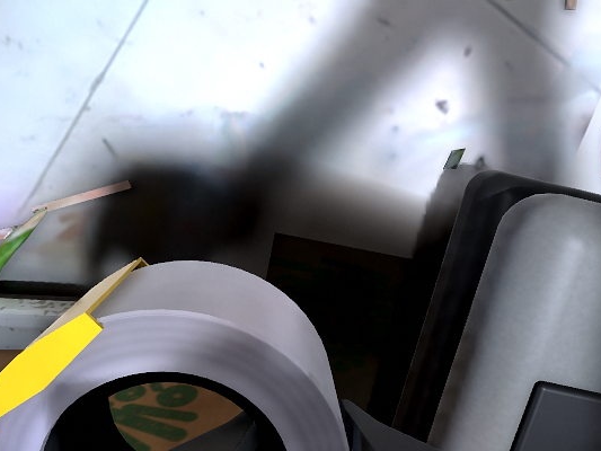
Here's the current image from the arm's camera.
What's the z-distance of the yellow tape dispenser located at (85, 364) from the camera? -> 128 mm
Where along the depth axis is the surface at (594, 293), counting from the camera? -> 343 mm
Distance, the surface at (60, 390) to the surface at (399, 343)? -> 469 mm
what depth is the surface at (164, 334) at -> 128 mm
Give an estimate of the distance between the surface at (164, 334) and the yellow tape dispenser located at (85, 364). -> 23 mm
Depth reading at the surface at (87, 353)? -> 128 mm
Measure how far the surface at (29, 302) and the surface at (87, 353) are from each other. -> 402 mm
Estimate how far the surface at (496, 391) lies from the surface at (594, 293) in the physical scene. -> 104 mm
